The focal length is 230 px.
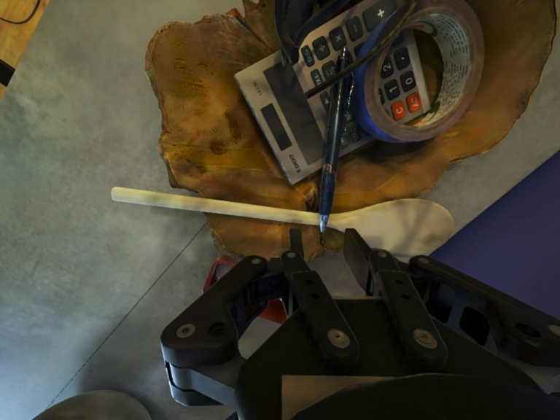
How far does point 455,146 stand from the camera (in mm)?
201

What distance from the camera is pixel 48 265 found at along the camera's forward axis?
28.0cm

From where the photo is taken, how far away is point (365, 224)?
0.211 m

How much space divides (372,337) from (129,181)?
267 mm

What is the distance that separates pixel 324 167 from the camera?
0.622 ft

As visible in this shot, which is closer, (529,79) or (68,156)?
(529,79)

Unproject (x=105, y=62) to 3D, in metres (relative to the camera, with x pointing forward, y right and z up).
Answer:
(0.214, -0.160, 0.135)

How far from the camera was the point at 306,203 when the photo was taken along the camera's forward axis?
224 mm

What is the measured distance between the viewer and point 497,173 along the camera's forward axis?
0.823 feet

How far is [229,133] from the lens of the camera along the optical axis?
20.4cm

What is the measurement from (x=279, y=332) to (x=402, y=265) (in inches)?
3.14

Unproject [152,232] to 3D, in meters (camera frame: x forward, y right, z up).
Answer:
(0.268, -0.146, -0.025)

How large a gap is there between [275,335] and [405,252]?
19.3 cm

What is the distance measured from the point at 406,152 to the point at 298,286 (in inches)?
7.28

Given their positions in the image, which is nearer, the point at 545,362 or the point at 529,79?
the point at 545,362

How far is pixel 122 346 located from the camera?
1.054 feet

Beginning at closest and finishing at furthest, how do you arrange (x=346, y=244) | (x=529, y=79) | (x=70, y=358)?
(x=346, y=244) → (x=529, y=79) → (x=70, y=358)
